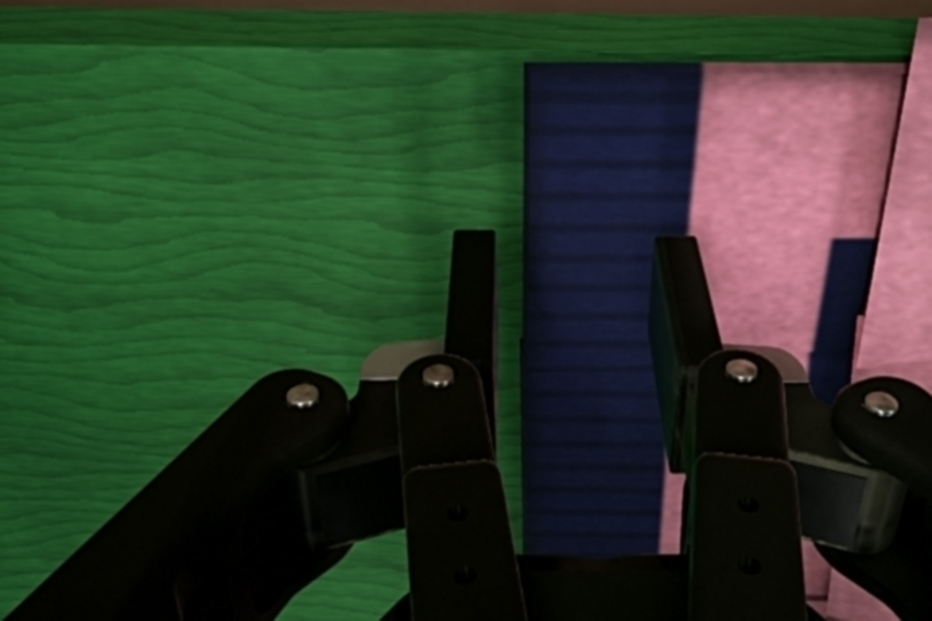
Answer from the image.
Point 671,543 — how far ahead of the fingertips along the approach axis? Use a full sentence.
To be level with point 671,543, the gripper must still advance 1.9 cm.

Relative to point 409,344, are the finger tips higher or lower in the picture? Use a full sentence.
The finger tips are higher in the picture.

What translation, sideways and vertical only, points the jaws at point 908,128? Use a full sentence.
The planar move that aligns the end effector with point 908,128 is 6.0 cm to the right and 2.3 cm up.

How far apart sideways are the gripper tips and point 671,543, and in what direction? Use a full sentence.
The side offset from the fingertips to point 671,543 works out to 2.7 cm to the right.

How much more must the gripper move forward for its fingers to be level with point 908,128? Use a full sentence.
The forward offset of point 908,128 from the gripper's fingertips along the approach axis is 1.3 cm.

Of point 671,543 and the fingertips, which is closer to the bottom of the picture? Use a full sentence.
Point 671,543 is nearer the bottom of the picture than the fingertips.

